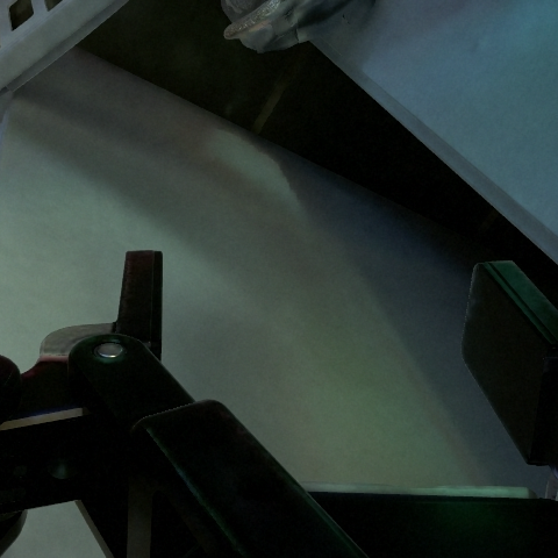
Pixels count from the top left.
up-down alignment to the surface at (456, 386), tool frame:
down 24 cm
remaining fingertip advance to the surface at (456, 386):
33 cm
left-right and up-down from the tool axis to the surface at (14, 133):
left 13 cm; down 8 cm
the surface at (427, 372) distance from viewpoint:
58 cm
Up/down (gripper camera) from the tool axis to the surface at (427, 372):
down
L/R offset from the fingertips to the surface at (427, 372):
right 15 cm
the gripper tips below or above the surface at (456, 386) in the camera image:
above
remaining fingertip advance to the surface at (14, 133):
40 cm
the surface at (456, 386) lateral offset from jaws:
right 17 cm
